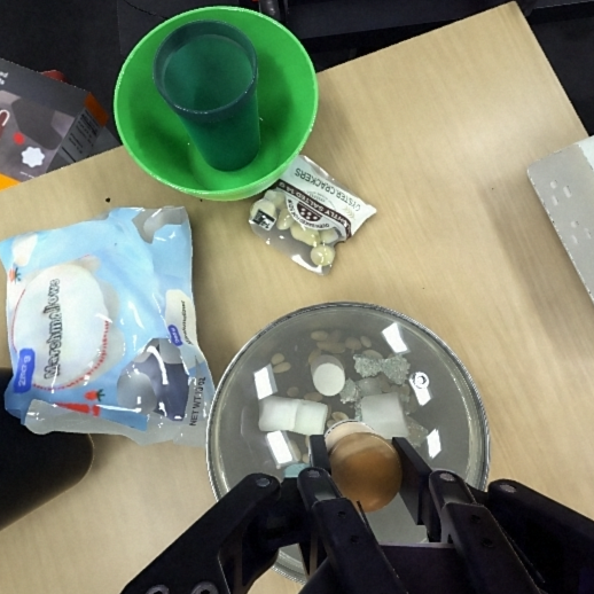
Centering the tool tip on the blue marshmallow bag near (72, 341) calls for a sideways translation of 179 millimeters left.
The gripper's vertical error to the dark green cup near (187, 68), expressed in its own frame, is 264 millimeters up.
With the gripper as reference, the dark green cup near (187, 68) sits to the left.
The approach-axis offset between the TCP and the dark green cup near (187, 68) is 105 millimeters.
